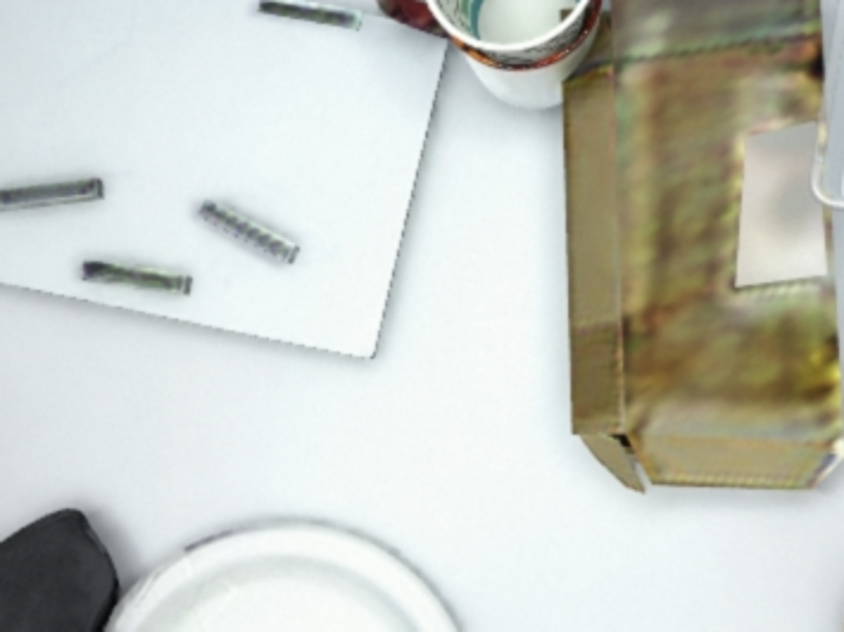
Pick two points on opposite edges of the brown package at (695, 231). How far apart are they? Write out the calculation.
True span ≈ 14.3 cm
Endpoints: (566, 235), (831, 228)
Span in the image = √((831 - 566)² + (235 - 228)²) = 265 px
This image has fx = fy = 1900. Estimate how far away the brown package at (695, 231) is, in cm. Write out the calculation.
Distance = focal length × true span / span in the image = 1900 × 14.3 / 265 = 102.5 cm
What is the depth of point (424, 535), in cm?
104.6
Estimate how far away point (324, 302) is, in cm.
106.3
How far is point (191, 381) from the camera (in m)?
1.07
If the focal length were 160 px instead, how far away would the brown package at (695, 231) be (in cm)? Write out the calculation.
Distance = focal length × true span / span in the image = 160 × 14.3 / 265 = 8.6 cm
